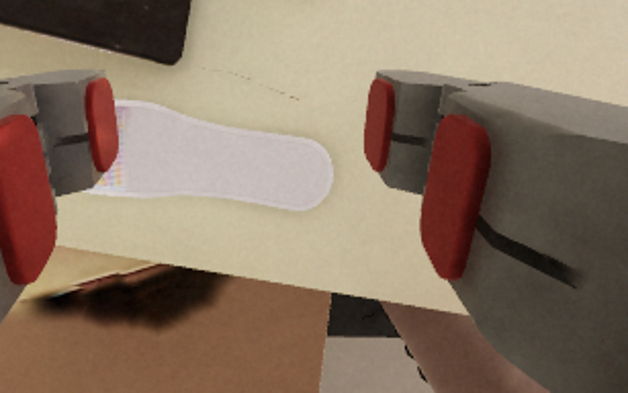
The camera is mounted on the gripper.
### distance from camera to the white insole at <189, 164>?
about 269 mm

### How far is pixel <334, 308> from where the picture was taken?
about 976 mm

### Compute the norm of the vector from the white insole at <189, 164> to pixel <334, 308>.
about 782 mm

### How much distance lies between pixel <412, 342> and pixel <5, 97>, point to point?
about 701 mm

